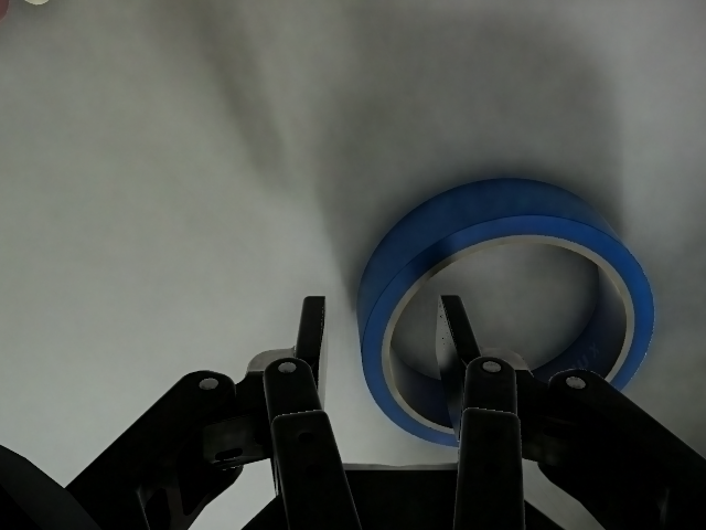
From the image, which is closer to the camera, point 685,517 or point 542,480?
point 685,517

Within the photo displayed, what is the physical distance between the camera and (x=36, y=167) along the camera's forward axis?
0.187m

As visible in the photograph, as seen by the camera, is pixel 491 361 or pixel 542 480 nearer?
pixel 491 361

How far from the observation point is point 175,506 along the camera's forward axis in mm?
132

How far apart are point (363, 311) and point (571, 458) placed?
78mm

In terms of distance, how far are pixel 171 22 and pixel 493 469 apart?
13.8 centimetres

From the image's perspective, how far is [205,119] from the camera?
18.1 cm

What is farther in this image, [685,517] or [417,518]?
[417,518]

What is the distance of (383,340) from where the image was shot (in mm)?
194

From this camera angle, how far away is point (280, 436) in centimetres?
12.1

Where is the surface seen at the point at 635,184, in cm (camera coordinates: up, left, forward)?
(2.5, -9.0, 19.6)

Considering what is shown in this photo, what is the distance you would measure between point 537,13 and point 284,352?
4.53 inches

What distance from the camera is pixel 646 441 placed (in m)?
0.127

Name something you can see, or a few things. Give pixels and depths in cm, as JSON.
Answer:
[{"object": "blue tape roll", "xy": [483, 218], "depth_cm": 17.5}]

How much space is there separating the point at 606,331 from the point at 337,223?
3.89 inches

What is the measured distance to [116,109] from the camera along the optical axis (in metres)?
0.179

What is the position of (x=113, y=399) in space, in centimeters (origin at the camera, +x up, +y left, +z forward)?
(-5.2, 9.2, 23.7)

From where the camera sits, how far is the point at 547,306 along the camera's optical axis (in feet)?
0.723
